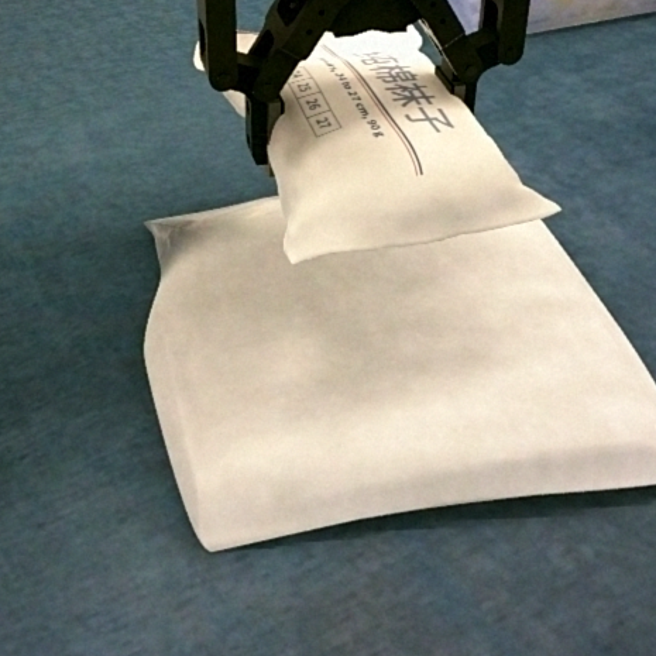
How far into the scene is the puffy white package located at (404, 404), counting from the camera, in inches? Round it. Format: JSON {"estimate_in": 17}
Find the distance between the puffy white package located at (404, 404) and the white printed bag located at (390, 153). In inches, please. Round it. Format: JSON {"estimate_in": 4}
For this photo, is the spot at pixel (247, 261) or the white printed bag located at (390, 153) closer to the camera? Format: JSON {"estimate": "white printed bag located at (390, 153)"}
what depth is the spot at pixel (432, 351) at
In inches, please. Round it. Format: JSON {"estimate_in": 18}
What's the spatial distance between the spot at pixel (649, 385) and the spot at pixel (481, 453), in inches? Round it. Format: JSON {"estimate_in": 4}
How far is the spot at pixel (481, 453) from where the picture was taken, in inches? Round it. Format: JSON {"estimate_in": 16}
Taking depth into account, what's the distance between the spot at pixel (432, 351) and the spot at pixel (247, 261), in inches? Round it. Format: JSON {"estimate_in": 4}
